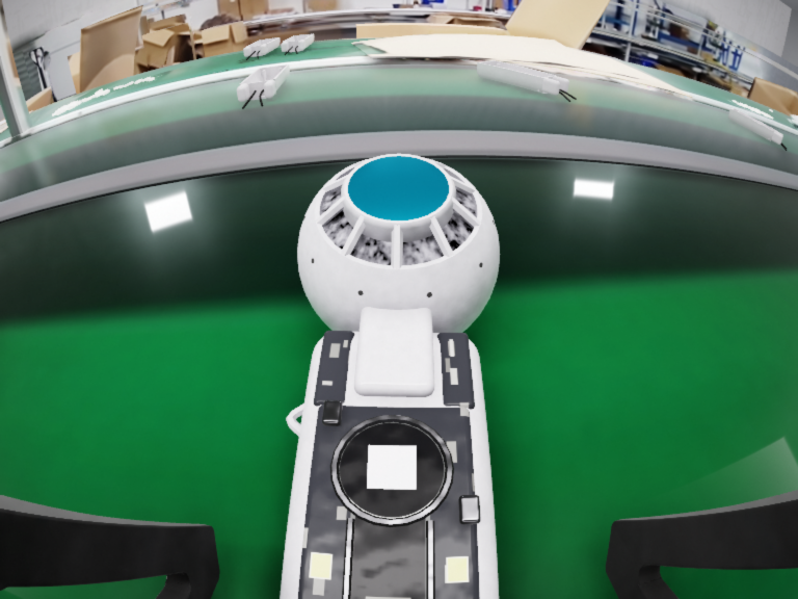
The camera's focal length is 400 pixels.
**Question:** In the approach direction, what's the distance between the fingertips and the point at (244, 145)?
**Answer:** Around 0.186 metres to go.

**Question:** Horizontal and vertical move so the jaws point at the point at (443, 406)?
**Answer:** Roughly 0.006 metres to the right and 0.036 metres up.

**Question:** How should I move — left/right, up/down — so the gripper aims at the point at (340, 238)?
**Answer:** Just 0.019 metres to the left and 0.078 metres up.

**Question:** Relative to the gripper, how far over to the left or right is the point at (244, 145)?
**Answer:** Just about 0.126 metres to the left.

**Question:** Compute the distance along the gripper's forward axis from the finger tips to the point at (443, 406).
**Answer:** The point at (443, 406) is 0.010 metres ahead.

